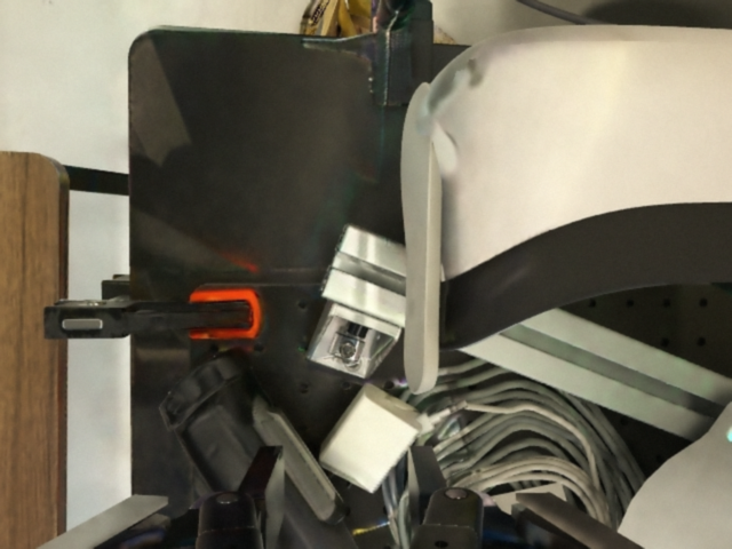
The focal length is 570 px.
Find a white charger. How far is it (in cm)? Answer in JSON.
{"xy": [383, 418], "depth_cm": 30.7}
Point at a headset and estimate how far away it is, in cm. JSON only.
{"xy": [580, 127], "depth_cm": 18.0}
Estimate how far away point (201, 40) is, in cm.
32.7
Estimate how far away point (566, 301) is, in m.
0.186
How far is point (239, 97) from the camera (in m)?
0.331
